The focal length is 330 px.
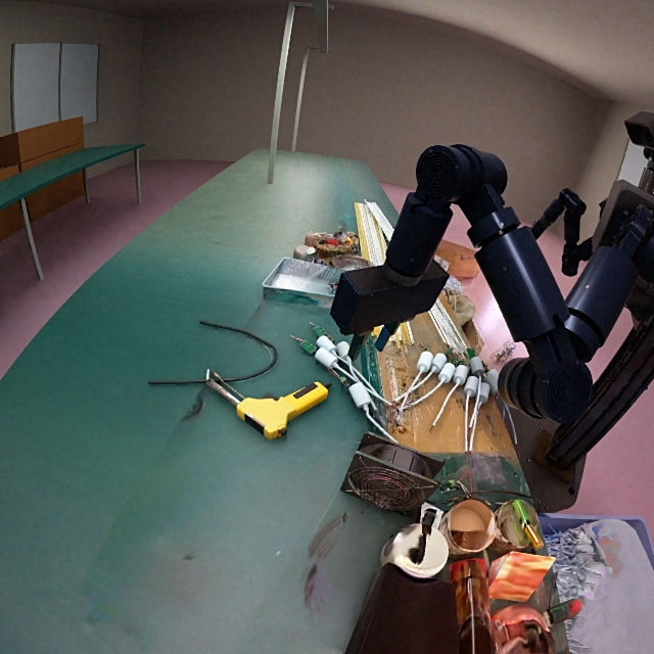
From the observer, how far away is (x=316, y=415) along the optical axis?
576 millimetres

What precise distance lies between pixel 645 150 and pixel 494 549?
38.22 inches

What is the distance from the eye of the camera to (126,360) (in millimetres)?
600

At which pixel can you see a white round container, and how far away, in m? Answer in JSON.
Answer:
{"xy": [412, 551], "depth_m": 0.335}

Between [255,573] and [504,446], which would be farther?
[504,446]

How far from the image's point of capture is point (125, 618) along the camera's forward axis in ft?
0.81

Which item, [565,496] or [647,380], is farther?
[565,496]

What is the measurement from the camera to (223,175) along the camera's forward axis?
190.3 centimetres

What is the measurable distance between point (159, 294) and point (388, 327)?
1.996ft

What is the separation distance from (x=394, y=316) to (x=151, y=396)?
449 millimetres

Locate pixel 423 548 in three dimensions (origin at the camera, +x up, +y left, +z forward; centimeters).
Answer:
(-27.6, -12.0, 33.9)

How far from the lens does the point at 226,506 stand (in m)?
0.42

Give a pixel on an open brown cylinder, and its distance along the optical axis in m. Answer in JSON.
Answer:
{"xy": [468, 514], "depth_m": 0.420}

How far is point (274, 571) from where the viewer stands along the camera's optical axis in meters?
0.35

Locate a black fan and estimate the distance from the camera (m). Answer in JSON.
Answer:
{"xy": [382, 460], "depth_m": 0.394}

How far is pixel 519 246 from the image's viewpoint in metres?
0.29

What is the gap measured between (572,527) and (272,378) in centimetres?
99.4

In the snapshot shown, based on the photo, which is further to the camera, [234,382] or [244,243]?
[244,243]

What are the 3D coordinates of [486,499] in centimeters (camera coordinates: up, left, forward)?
(-29.2, -27.1, 46.6)

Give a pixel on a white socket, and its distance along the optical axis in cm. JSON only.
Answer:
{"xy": [359, 396], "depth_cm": 58.7}

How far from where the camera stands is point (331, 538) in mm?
401
